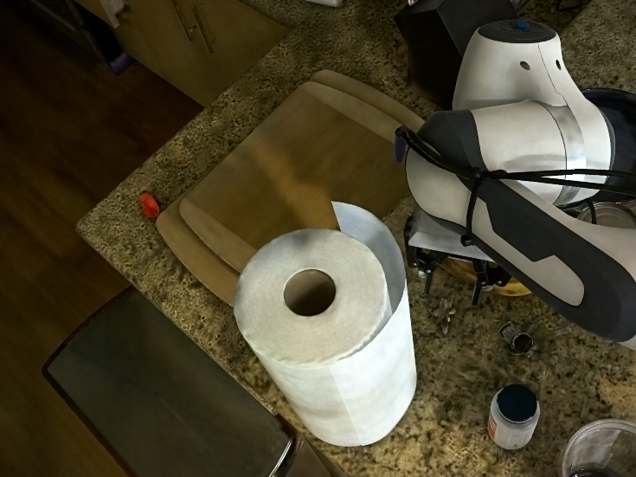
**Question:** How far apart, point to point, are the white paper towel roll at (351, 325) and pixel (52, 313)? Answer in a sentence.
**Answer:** A string stretched from the white paper towel roll at (351, 325) to pixel (52, 313) would measure 174 centimeters.

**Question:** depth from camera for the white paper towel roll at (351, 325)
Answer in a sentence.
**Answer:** The distance between the lens and the white paper towel roll at (351, 325) is 62 centimeters.

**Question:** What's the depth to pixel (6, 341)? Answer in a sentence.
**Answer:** Relative to the camera, pixel (6, 341) sits at a depth of 211 centimeters.

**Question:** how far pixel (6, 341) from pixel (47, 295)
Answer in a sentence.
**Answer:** The estimated distance from pixel (47, 295) to pixel (6, 341) is 18 centimeters.

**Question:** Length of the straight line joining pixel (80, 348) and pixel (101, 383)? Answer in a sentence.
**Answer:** Pixel (101, 383) lies at a distance from pixel (80, 348) of about 9 centimeters.

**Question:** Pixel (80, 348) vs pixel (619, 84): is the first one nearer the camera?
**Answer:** nope

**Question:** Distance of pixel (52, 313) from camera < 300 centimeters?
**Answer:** yep

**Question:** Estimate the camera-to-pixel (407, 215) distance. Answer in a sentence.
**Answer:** Pixel (407, 215) lies at roughly 99 centimeters from the camera.

